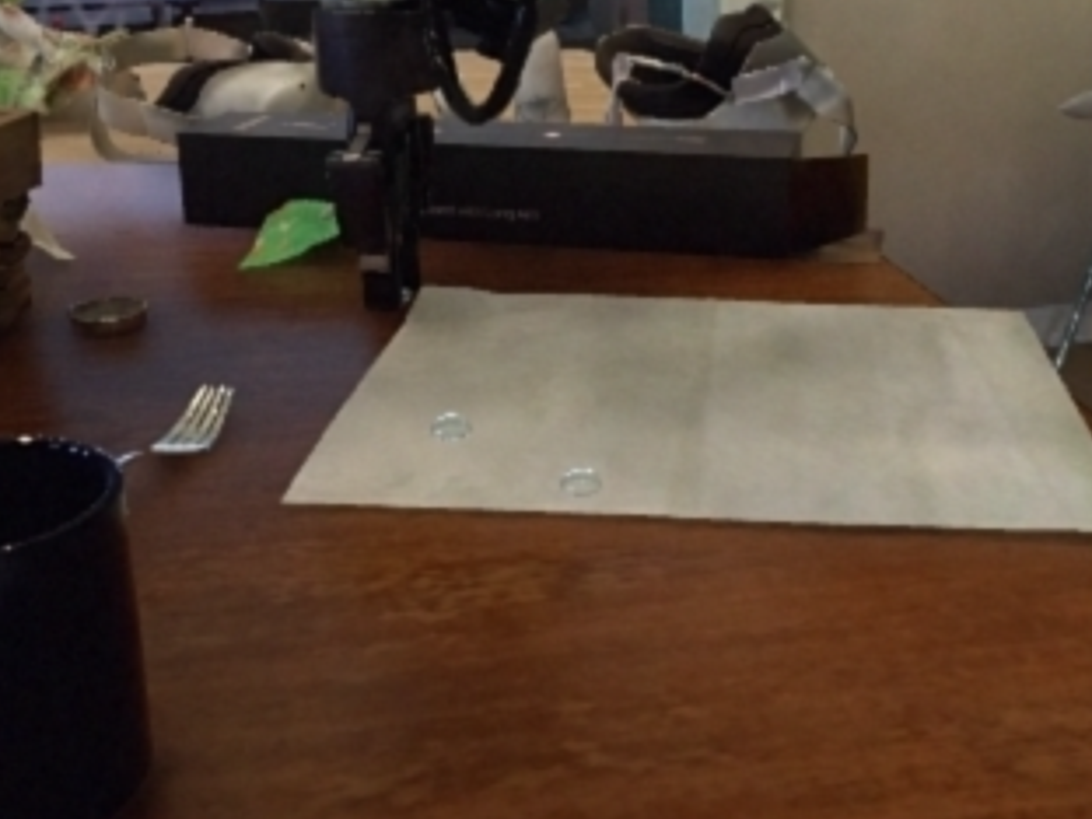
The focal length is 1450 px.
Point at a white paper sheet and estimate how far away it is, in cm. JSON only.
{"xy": [929, 400], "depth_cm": 70.6}
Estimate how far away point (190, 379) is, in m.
0.75
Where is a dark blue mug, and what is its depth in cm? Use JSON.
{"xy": [19, 656], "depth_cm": 38.3}
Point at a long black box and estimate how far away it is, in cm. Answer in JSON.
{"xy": [582, 183], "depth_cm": 96.0}
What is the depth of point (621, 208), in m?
0.96
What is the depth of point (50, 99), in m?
1.35
